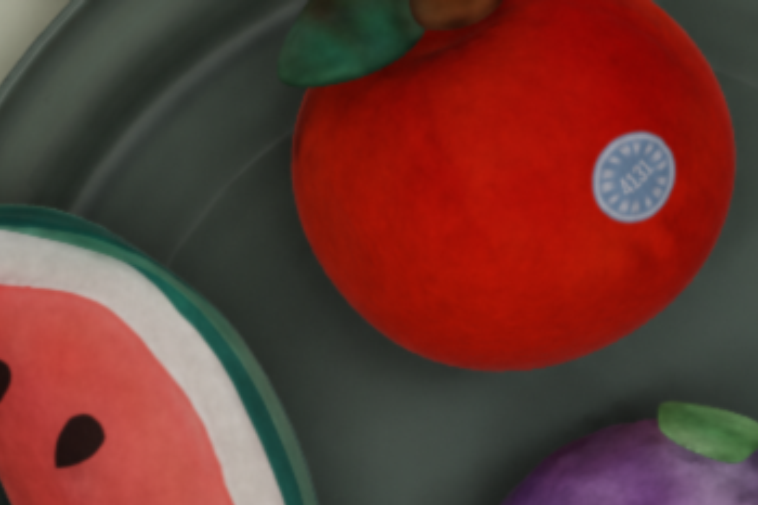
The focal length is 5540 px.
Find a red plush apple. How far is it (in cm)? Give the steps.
Pixel: (525, 202)
Endpoints: (292, 185), (733, 185)
Apparent span = 733 - 292 = 441 px
Real span: about 8.0 cm
Distance from the camera = focal length * real span / apparent span = 5540 * 8.0 / 441 = 100.5 cm
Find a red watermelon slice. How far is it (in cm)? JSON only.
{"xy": [122, 363], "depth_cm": 99.6}
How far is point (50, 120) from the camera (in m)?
1.040
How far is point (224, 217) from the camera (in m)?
1.056
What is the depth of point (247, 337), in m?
1.052
